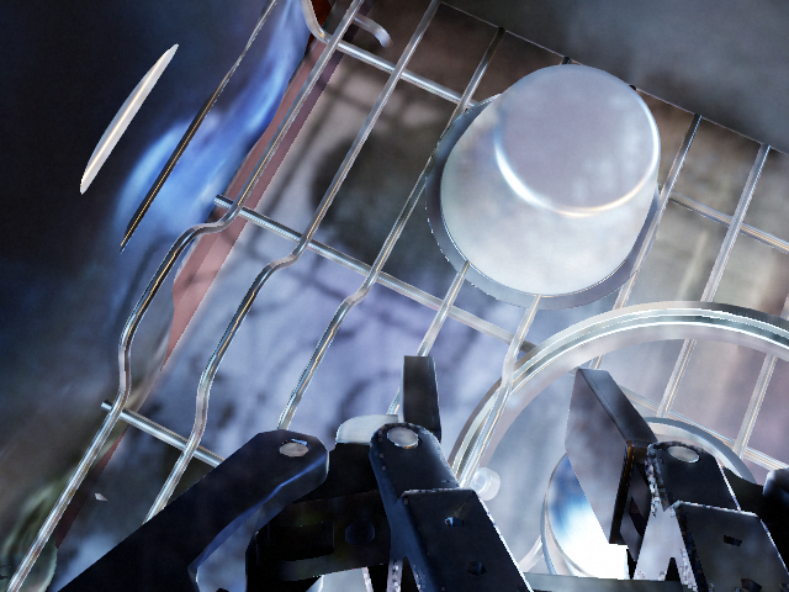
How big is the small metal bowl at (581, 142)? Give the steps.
Physical size ~ 9.0 cm
Opposite edges: (543, 68), (543, 310)
Apparent size = 310 - 68 = 242 px
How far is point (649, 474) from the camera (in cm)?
12.4
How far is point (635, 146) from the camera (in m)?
0.242
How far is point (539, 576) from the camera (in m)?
0.097
